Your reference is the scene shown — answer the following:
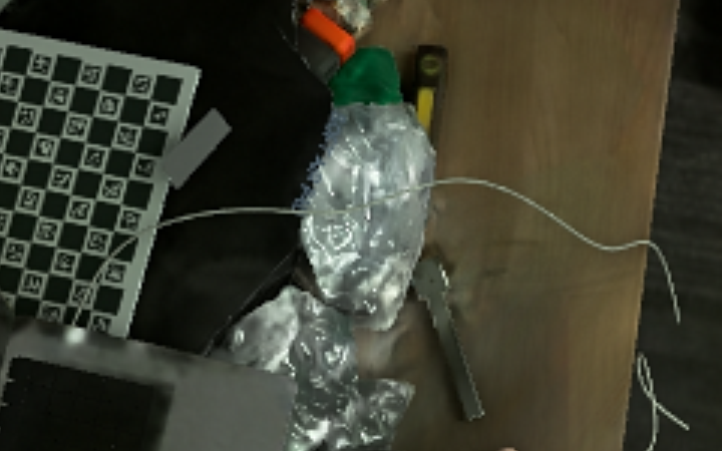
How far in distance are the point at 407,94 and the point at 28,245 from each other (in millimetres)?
366

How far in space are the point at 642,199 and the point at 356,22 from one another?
0.899ft

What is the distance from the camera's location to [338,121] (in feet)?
11.635

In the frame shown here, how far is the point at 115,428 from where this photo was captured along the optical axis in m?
3.437

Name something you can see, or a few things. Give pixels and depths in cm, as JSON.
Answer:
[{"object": "calibration board", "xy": [4, 163], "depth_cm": 349.4}, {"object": "clear plastic bag", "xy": [335, 251], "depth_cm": 352.7}]

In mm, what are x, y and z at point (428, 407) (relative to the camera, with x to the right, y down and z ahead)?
(54, 146, 3585)

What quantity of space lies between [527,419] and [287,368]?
219 millimetres

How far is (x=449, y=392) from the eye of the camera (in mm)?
3590

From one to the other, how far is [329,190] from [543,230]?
7.98 inches

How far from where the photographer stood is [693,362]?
4340mm

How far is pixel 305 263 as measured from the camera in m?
3.541

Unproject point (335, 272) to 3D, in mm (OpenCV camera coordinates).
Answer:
(-20, 37, 3526)

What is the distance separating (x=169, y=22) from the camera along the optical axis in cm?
353.8

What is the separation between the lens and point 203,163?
3486 millimetres

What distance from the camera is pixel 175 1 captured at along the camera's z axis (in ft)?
11.667
